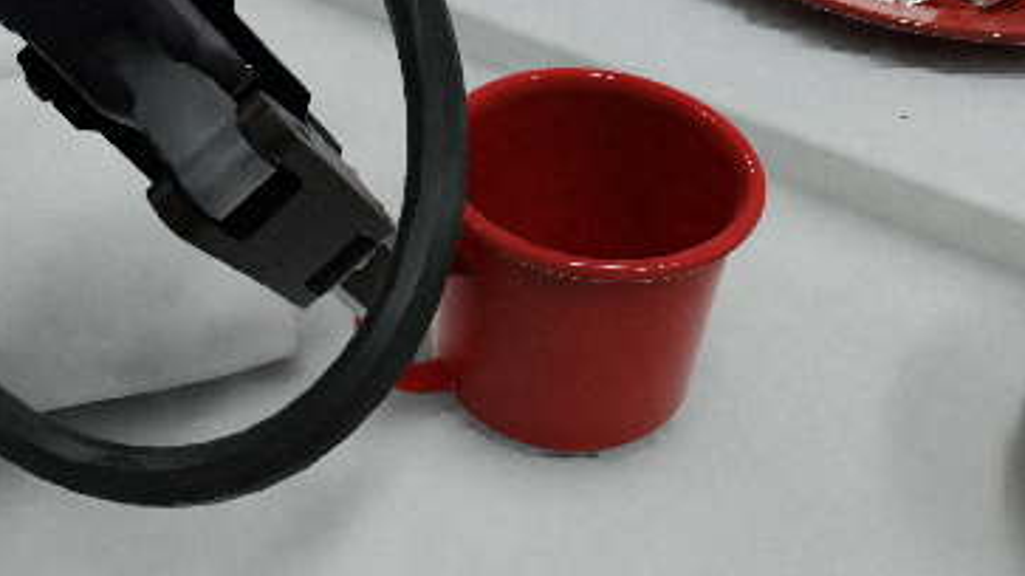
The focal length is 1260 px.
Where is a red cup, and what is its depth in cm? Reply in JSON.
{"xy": [552, 255], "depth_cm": 31.3}
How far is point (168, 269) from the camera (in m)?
0.39
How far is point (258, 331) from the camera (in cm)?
38.0
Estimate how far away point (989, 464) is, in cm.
36.9
